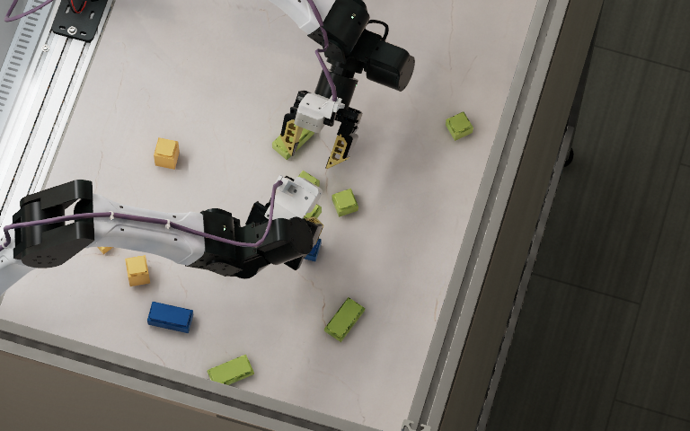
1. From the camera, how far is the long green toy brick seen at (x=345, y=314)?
It's 12.3 feet away.
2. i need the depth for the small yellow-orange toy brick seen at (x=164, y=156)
I'd estimate 12.5 feet.
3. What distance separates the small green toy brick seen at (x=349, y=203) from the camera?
Roughly 12.5 feet.
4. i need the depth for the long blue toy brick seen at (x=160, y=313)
It's 12.2 feet away.
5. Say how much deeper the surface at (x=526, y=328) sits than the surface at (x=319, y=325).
2.8 feet, approximately.
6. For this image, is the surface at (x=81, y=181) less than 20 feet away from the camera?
yes
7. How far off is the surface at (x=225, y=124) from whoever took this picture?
Close to 12.7 feet.
